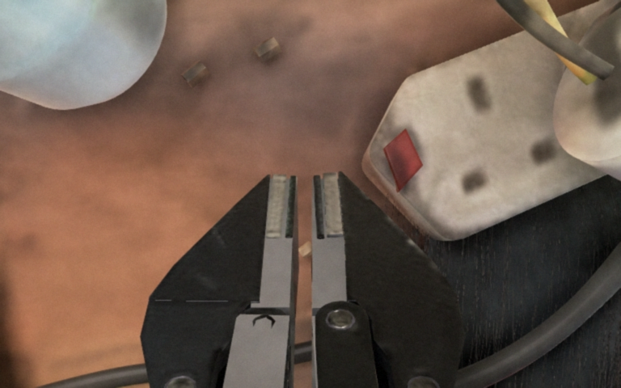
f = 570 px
In camera coordinates, the tiny metal cylinder near (193, 73) has a depth of 18.5 centimetres.
Of the spot at pixel (557, 117) and the spot at pixel (608, 322), the one nearer the lens is the spot at pixel (557, 117).
The spot at pixel (55, 25) is at a depth of 12.8 centimetres.
From where the picture was taken, the spot at pixel (531, 41) is about 16.7 centimetres away.
The distance between the camera and the spot at pixel (533, 97) comes out to 16.5 centimetres.
The spot at pixel (574, 20) has a depth from the camera of 16.8 centimetres.
